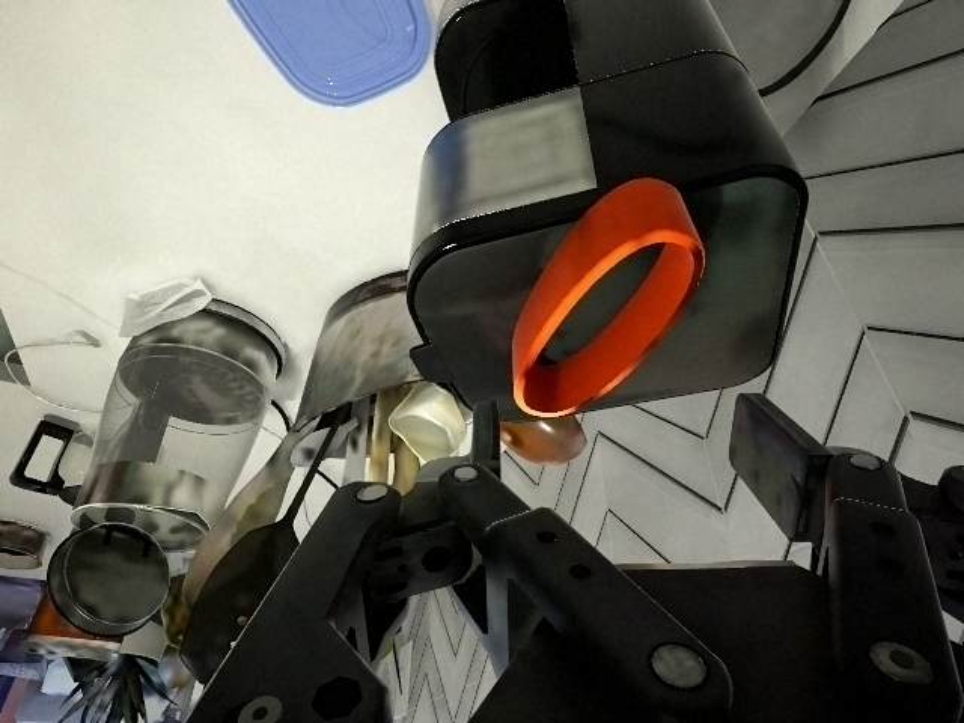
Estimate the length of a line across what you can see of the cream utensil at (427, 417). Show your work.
True span ≈ 7.2 cm
Edge pixels: (406, 396), (459, 449)
Span in pixels = sqrt((459 - 406)^2 + (449 - 396)^2) = 75 px
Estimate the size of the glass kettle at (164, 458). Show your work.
True span ≈ 30.6 cm
Edge pixels: (96, 636), (219, 316)
Span in pixels = sqrt((219 - 96)^2 + (636 - 316)^2) = 343 px
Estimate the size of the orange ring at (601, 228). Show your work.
True span ≈ 10.6 cm
Edge pixels: (519, 406), (683, 200)
Span in pixels = sqrt((683 - 519)^2 + (406 - 200)^2) = 263 px
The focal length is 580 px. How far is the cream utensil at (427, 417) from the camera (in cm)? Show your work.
Distance from the camera = focal length * true span / span in pixels = 580 * 7.2 / 75 = 55.7 cm
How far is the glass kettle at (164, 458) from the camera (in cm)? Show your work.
Distance from the camera = focal length * true span / span in pixels = 580 * 30.6 / 343 = 51.7 cm
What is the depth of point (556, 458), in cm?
39.9
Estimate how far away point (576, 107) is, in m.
0.25
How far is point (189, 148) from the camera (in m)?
0.48
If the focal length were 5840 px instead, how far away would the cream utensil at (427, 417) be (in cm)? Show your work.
Distance from the camera = focal length * true span / span in pixels = 5840 * 7.2 / 75 = 560.6 cm
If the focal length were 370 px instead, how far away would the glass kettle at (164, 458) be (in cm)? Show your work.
Distance from the camera = focal length * true span / span in pixels = 370 * 30.6 / 343 = 33.0 cm
